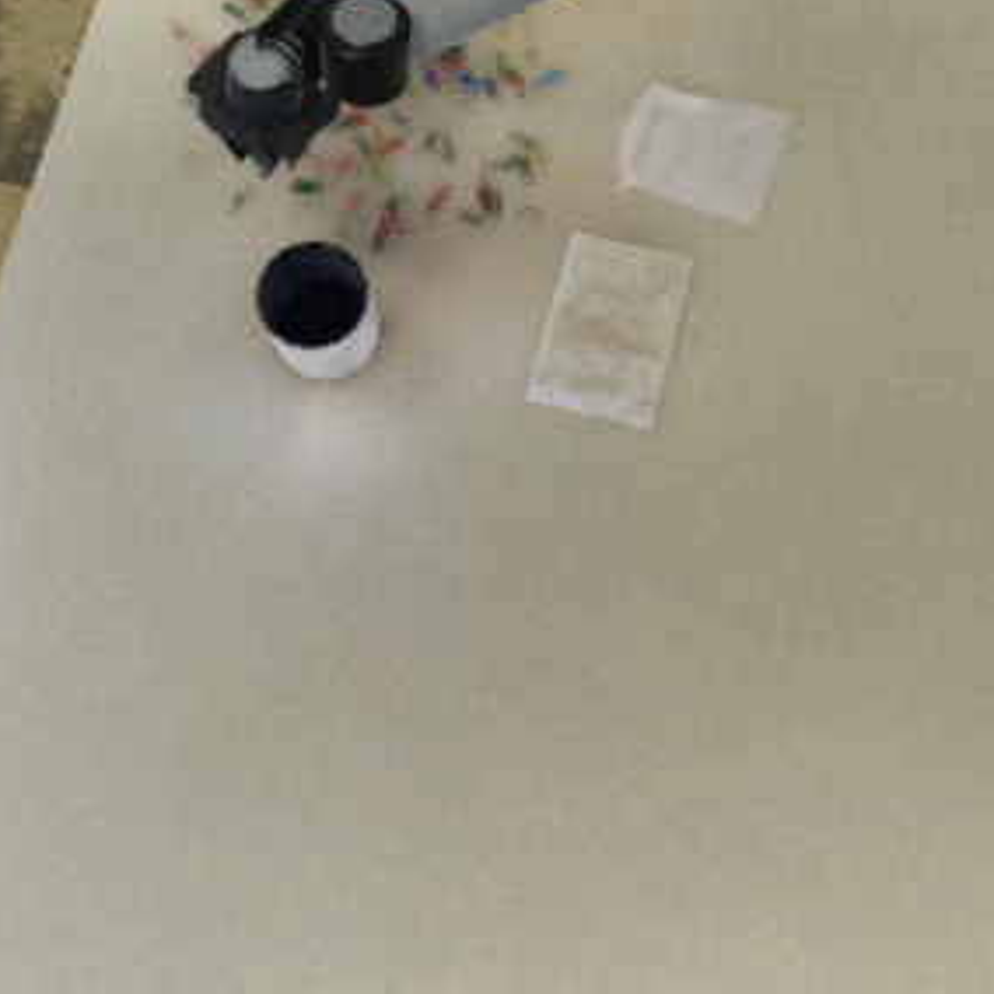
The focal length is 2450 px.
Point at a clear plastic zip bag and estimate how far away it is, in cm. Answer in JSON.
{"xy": [610, 372], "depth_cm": 193.1}
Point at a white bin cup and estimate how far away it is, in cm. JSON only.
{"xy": [309, 302], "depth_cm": 194.9}
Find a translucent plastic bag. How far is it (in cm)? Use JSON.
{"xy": [726, 148], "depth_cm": 194.8}
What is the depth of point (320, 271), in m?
1.928
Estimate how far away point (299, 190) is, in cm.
197.3
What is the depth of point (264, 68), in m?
1.726
